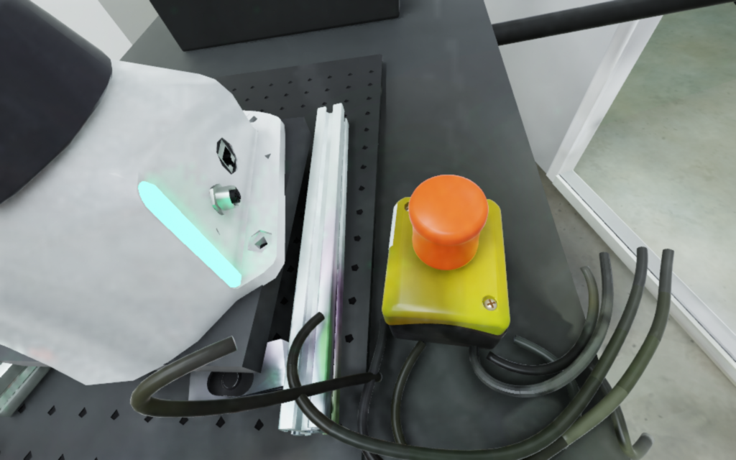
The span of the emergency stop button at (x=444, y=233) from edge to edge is 34 millimeters.
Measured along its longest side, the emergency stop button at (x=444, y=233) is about 49 millimeters.
